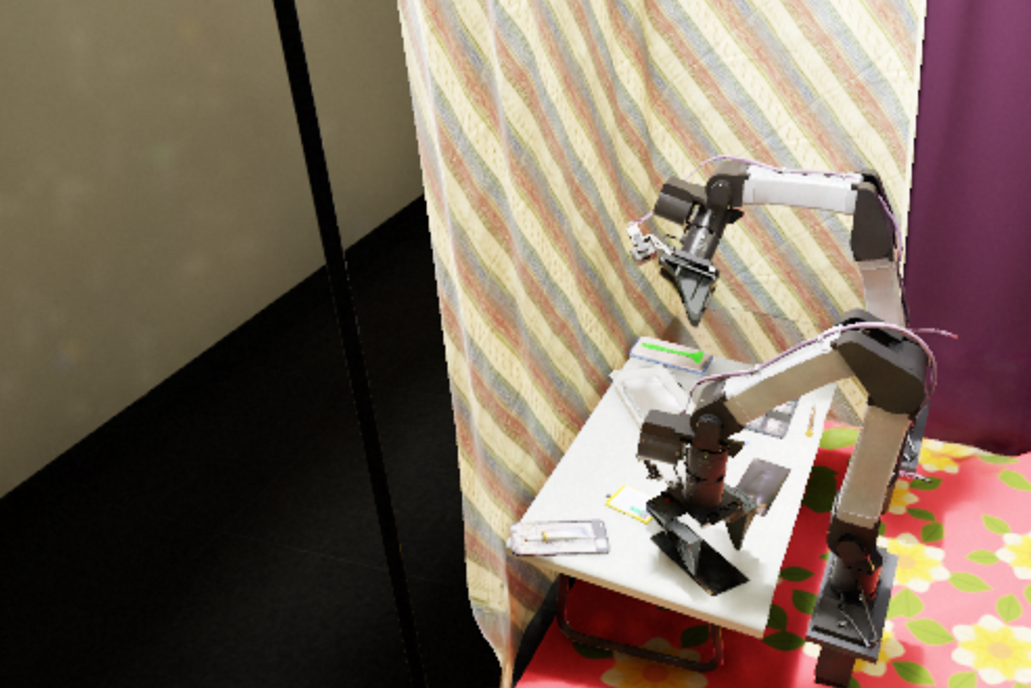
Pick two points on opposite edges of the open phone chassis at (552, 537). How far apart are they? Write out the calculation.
Actual span ≈ 15.4 cm
Endpoints: (510, 537), (608, 537)
Span in pixels = 608 - 510 = 98 px
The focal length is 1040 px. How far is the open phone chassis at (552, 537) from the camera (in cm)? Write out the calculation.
Depth = focal length · actual span / span in pixels = 1040 · 15.4 / 98 = 163.4 cm
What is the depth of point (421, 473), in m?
2.254
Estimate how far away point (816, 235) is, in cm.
206.4
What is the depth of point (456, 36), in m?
1.340
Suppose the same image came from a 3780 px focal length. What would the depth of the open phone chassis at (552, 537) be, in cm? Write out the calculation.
Depth = focal length · actual span / span in pixels = 3780 · 15.4 / 98 = 594.0 cm
